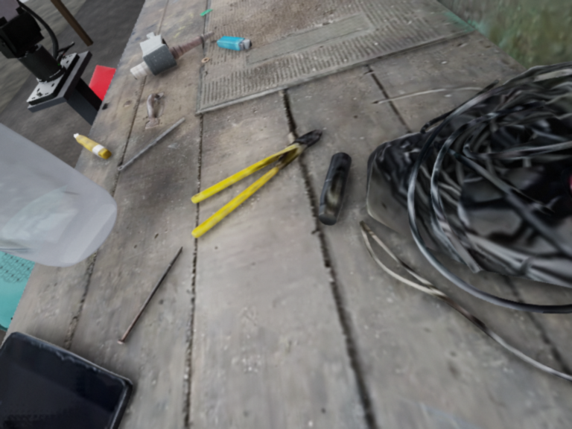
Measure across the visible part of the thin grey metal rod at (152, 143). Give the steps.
Real span ≈ 13.3 cm
Edges: (118, 170), (185, 118)
Apparent span = sqrt((185 - 118)^2 + (170 - 118)^2) = 85 px
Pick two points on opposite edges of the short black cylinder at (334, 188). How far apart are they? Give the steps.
Real span ≈ 2.3 cm
Edges: (323, 186), (345, 190)
Apparent span = sqrt((345 - 323)^2 + (190 - 186)^2) = 22 px
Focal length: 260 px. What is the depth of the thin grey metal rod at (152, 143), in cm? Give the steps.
Distance from the camera = focal length * real span / apparent span = 260 * 13.3 / 85 = 40.7 cm
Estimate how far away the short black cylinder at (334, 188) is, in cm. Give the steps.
Distance from the camera = focal length * real span / apparent span = 260 * 2.3 / 22 = 27.2 cm
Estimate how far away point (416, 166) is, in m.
0.23
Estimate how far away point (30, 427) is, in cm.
22.4
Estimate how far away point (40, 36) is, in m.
0.59
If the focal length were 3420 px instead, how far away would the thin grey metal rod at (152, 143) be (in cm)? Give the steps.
Distance from the camera = focal length * real span / apparent span = 3420 * 13.3 / 85 = 535.1 cm
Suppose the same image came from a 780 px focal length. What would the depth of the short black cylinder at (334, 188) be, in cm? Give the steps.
Distance from the camera = focal length * real span / apparent span = 780 * 2.3 / 22 = 81.5 cm
